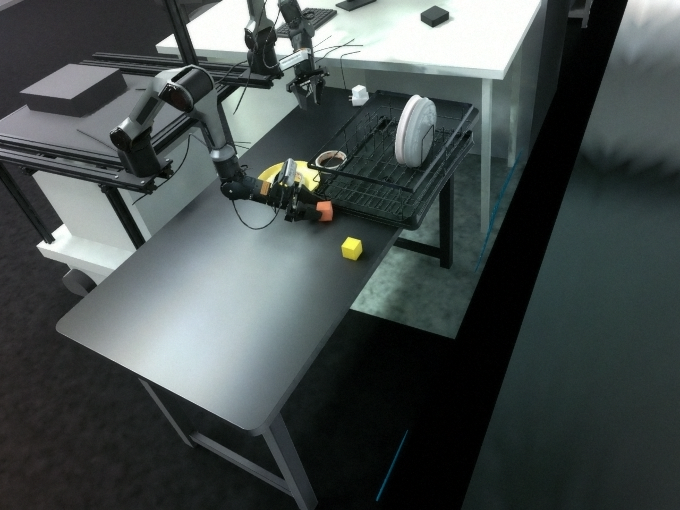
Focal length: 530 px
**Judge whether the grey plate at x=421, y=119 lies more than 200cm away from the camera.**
No.

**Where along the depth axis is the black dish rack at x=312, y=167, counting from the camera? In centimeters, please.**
Maybe 132cm.

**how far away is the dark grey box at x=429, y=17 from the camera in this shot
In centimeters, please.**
I'd say 190cm.

